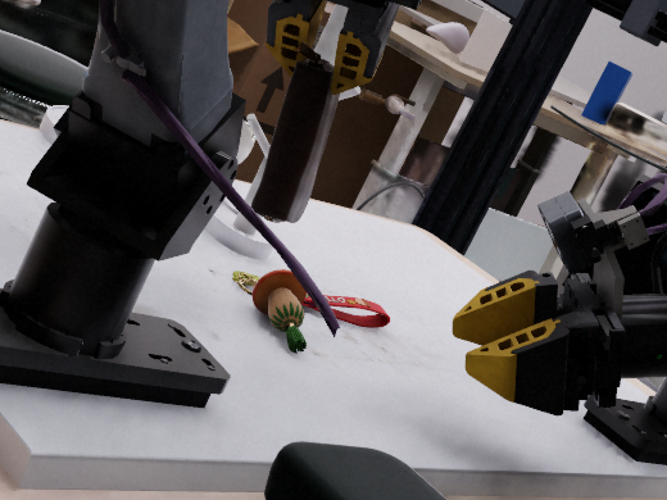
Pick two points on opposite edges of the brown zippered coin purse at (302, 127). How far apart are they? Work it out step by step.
Real size ≈ 10.8 cm
Edge pixels: (274, 222), (323, 59)
Size in pixels = √((323 − 274)² + (222 − 59)²) = 170 px
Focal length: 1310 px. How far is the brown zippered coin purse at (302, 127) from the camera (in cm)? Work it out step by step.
Distance from the camera = focal length × real size / size in pixels = 1310 × 10.8 / 170 = 83.2 cm
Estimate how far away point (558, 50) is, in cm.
225.6
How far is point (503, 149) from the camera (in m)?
2.288
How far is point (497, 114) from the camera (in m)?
2.248
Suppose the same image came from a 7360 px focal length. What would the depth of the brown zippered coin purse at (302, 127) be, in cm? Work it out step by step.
Distance from the camera = focal length × real size / size in pixels = 7360 × 10.8 / 170 = 467.6 cm
